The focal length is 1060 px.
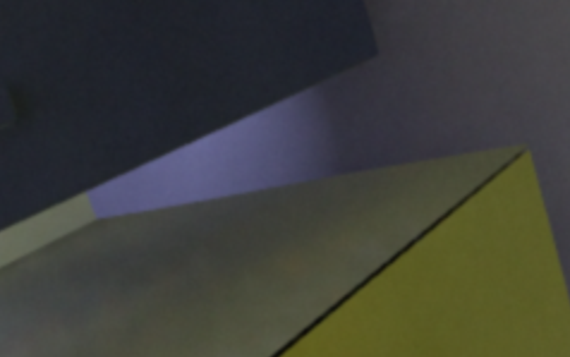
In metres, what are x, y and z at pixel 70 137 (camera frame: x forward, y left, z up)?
(0.661, 0.128, 0.025)

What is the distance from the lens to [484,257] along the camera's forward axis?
2.879ft

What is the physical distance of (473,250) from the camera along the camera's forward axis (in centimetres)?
86.2

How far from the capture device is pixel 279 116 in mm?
1129

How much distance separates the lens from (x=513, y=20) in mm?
948

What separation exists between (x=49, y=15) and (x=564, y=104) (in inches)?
19.27

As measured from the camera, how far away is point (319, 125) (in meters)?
1.104

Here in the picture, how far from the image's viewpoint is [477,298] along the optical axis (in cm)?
85.8

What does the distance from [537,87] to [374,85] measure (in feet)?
0.564

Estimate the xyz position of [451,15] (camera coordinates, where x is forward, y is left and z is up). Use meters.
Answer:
(0.981, -0.156, 0.153)

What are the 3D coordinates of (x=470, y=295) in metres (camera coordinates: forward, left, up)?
(0.848, -0.150, -0.095)

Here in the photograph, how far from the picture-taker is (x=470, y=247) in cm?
86.0

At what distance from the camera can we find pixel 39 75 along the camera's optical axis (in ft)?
2.127

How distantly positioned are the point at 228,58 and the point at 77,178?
0.177 m

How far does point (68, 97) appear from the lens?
664mm
